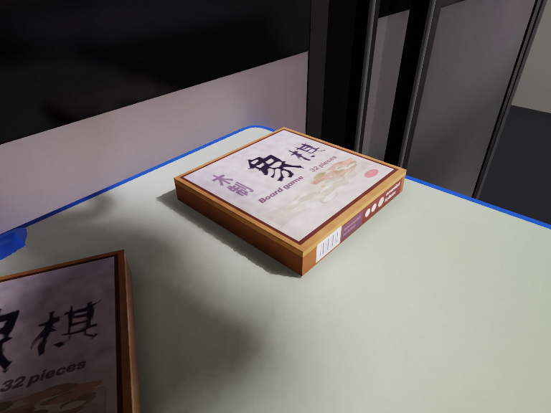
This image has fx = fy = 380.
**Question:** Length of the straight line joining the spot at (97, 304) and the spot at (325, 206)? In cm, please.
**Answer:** Estimated: 13.3 centimeters.

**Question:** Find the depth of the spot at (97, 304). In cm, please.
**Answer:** I'd say 17.4 centimeters.

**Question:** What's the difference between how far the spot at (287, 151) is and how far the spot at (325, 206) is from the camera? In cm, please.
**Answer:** I'd say 6.1 centimeters.

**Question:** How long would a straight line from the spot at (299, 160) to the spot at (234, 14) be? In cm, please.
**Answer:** They're about 14.4 centimeters apart.

